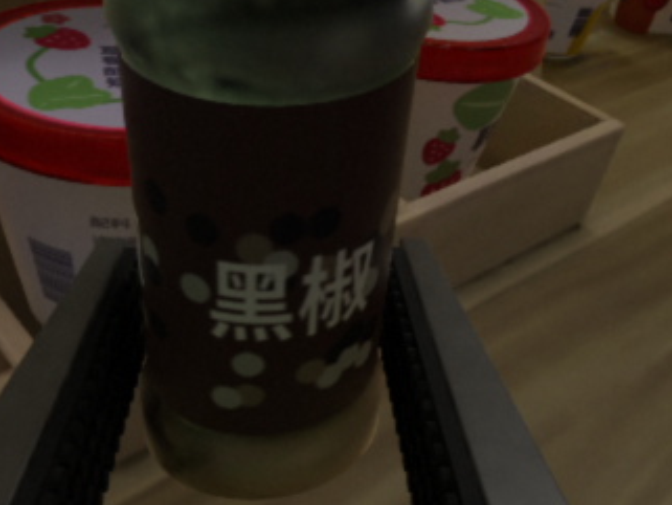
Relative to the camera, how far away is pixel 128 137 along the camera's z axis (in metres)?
0.091

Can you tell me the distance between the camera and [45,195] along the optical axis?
7.80 inches

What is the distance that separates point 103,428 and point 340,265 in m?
0.040

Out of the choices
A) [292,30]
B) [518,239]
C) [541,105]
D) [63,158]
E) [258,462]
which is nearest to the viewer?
[292,30]

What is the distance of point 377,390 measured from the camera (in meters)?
0.128

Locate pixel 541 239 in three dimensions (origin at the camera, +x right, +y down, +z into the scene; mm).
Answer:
(90, -6, 342)

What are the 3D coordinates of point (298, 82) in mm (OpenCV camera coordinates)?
(-4, -17, 75)

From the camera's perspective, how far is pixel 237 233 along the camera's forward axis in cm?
8.9

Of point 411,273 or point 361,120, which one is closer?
point 361,120

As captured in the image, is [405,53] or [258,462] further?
[258,462]

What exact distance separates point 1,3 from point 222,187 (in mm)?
366

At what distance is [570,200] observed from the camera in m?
0.340

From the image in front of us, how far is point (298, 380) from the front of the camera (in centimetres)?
10.8

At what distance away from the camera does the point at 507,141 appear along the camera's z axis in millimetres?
373

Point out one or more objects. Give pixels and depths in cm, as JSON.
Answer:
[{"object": "spice jar", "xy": [279, 103], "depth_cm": 7.7}]

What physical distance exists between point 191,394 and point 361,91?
0.177 feet

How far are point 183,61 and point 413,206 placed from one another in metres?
0.190

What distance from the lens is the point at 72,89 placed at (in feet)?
0.659
